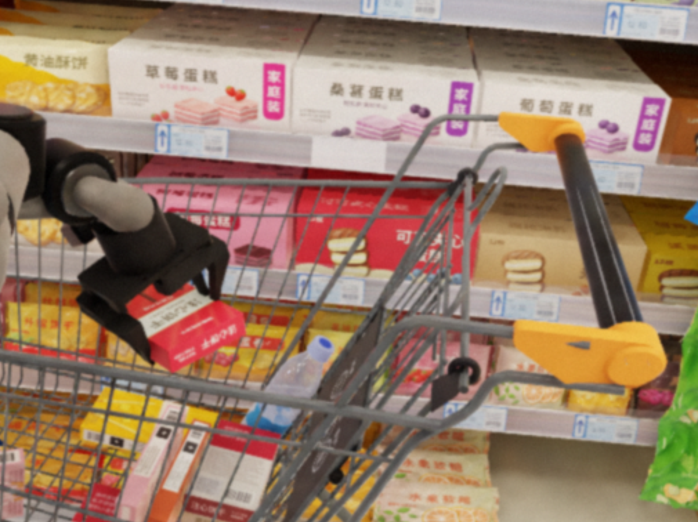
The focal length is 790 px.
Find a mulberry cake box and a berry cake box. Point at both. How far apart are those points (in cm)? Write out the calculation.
Mulberry cake box: at (315, 84), depth: about 97.8 cm
Berry cake box: at (256, 82), depth: about 98.2 cm
Offset across the image: about 7.4 cm
Depth offset = 98.2 - 97.8 = 0.4 cm
Distance = sqrt(offset across the image^2 + depth offset^2) = sqrt(7.4^2 + 0.4^2) = 7.4 cm
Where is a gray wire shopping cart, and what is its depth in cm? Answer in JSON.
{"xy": [349, 390], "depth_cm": 54.8}
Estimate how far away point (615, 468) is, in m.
1.407
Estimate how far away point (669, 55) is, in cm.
126.8
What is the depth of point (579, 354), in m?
0.494
